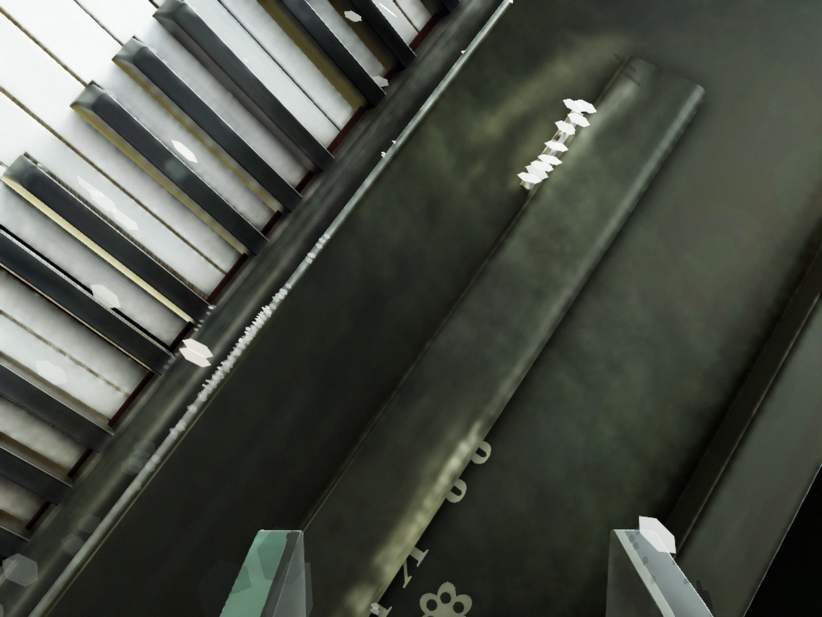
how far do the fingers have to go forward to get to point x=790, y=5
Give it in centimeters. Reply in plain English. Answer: Estimated 22.2cm.
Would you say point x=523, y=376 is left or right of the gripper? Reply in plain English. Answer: The answer is right.
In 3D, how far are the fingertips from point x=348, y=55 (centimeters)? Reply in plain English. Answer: Around 29.4cm to point x=348, y=55.
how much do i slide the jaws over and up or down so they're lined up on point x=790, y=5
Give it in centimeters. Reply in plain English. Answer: Just 15.6cm right and 13.8cm up.
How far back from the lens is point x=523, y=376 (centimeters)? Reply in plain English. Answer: 26.7cm or so.
